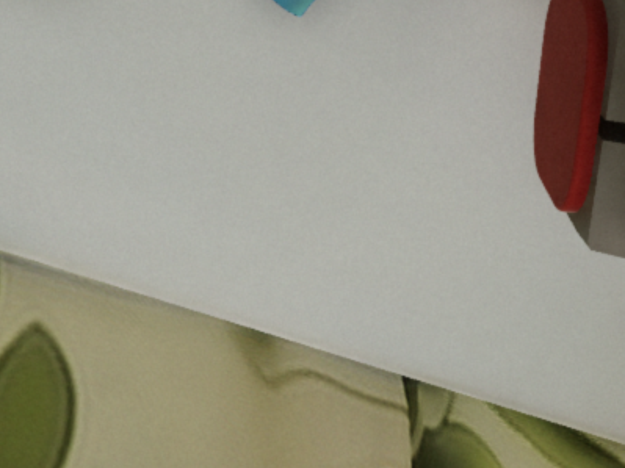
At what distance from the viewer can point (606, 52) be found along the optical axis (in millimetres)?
111

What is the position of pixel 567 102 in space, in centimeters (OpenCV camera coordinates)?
(3.6, -1.9, 12.1)

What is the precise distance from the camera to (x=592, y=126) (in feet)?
0.374

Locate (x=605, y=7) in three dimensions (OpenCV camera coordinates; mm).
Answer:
(38, -30, 113)

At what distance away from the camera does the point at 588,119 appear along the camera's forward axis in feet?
0.373

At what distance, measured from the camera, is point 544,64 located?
0.138 meters

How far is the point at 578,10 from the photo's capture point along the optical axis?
0.382 ft

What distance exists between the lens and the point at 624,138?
11.3 centimetres

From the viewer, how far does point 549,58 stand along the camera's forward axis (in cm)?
13.4

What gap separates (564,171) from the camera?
0.399 feet

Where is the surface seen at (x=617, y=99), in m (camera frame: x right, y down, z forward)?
(0.039, -0.017, 0.110)

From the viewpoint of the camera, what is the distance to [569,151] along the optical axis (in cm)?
11.9
